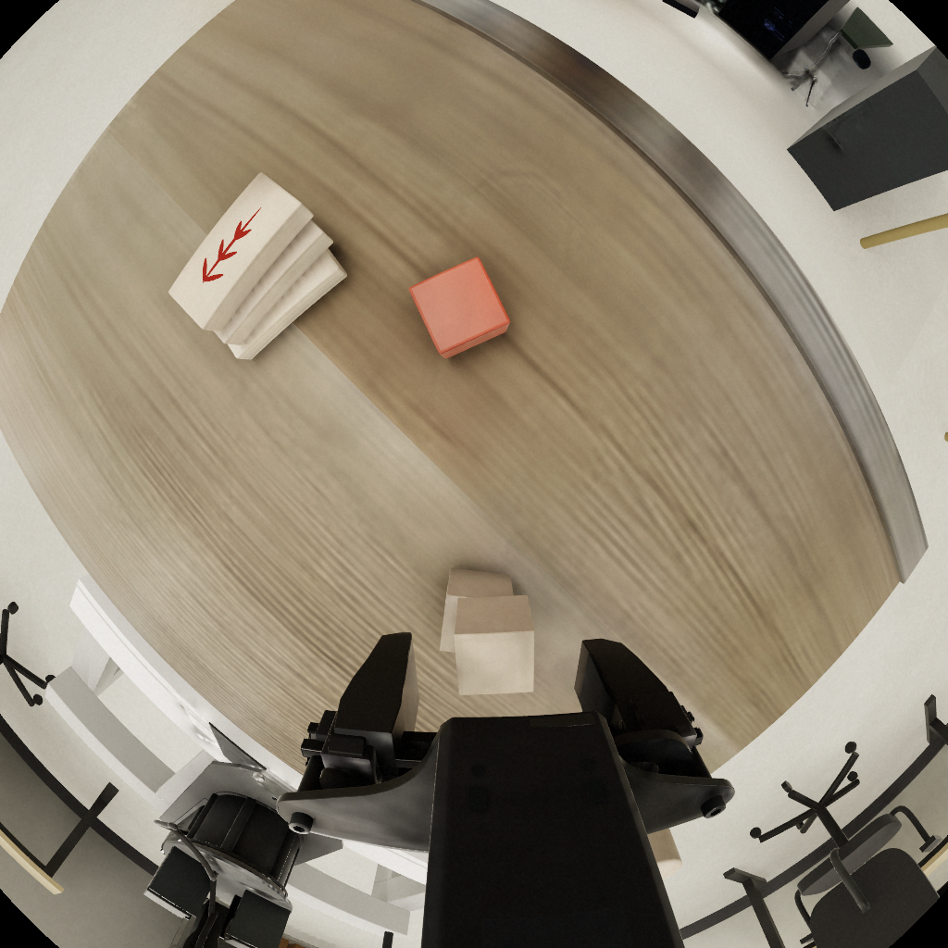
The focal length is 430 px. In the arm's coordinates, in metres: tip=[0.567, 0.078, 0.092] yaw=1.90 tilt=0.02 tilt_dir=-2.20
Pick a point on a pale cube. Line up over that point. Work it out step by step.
Pale cube: at (492, 662)
Spot straight below the gripper: (497, 642)
Offset right in the image ≈ -0.001 m
Offset up in the image ≈ -0.009 m
Image right, in the arm's axes = (cos(yaw), sin(yaw)) = (cos(1.90), sin(1.90)) = (-0.323, 0.946)
Image up, in the arm's axes = (-sin(yaw), cos(yaw)) = (-0.946, -0.323)
Move = offset right × image right + offset up × image up = -0.001 × (-0.323, 0.946) + (-0.009) × (-0.946, -0.323) = (0.009, 0.002) m
New position = tip + move = (0.567, 0.078) + (0.009, 0.002) = (0.576, 0.080) m
Distance to move = √(0.009² + 0.002²) = 0.009 m
Lined up already (within 0.02 m)? 0.009 < 0.02, so yes
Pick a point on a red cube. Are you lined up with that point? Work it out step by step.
Red cube: at (447, 307)
Spot straight below the gripper: (497, 642)
Offset right in the image ≈ -0.017 m
Offset up in the image ≈ 0.117 m
Image right, in the arm's axes = (cos(yaw), sin(yaw)) = (cos(1.90), sin(1.90)) = (-0.323, 0.946)
Image up, in the arm's axes = (-sin(yaw), cos(yaw)) = (-0.946, -0.323)
Move = offset right × image right + offset up × image up = -0.017 × (-0.323, 0.946) + 0.117 × (-0.946, -0.323) = (-0.105, -0.054) m
New position = tip + move = (0.567, 0.078) + (-0.105, -0.054) = (0.462, 0.024) m
Distance to move = √((-0.105)² + (-0.054)²) = 0.118 m
Lined up (within 0.02 m)? 0.118 ≥ 0.02, so no
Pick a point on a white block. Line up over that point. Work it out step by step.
White block: at (251, 218)
Spot straight below the gripper: (497, 642)
Offset right in the image ≈ -0.091 m
Offset up in the image ≈ 0.157 m
Image right, in the arm's axes = (cos(yaw), sin(yaw)) = (cos(1.90), sin(1.90)) = (-0.323, 0.946)
Image up, in the arm's axes = (-sin(yaw), cos(yaw)) = (-0.946, -0.323)
Move = offset right × image right + offset up × image up = -0.091 × (-0.323, 0.946) + 0.157 × (-0.946, -0.323) = (-0.119, -0.137) m
New position = tip + move = (0.567, 0.078) + (-0.119, -0.137) = (0.448, -0.059) m
Distance to move = √((-0.119)² + (-0.137)²) = 0.181 m
Lined up already (within 0.02 m)? 0.181 ≥ 0.02, so no
